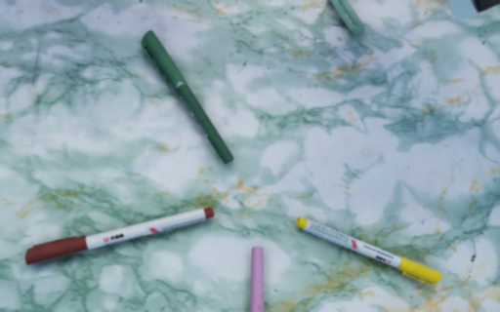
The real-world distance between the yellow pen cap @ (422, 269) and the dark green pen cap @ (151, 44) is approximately 12 in.
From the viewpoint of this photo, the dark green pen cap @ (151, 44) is 14 in away.
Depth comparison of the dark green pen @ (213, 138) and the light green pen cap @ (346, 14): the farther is the light green pen cap.
